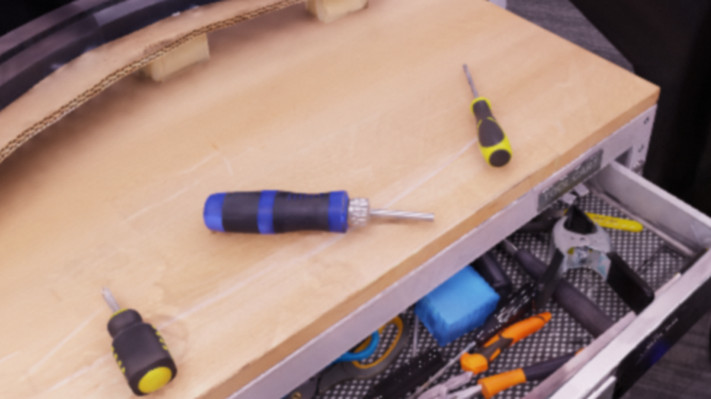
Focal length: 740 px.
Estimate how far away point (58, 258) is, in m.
0.58
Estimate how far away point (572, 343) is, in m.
0.66
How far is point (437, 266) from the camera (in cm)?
61.5
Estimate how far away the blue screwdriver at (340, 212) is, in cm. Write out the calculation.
Real size ~ 17.2 cm
Edge pixels: (203, 212), (423, 212)
Apparent size = 423 - 203 = 220 px
Distance from the camera = focal length * real size / apparent size = 740 * 17.2 / 220 = 57.9 cm
